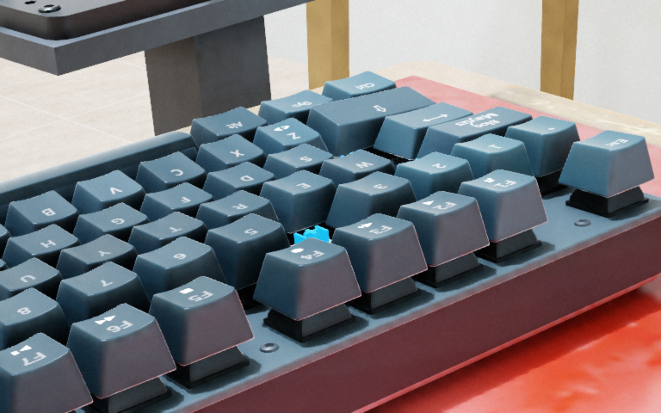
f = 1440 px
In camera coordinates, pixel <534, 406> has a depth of 33.3cm.
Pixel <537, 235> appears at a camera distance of 36.2cm.
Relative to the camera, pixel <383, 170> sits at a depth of 37.6cm.
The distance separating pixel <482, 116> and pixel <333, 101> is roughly 4.7cm.
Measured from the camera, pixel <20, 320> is 30.1cm away.
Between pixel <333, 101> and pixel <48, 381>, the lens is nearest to pixel <48, 381>.
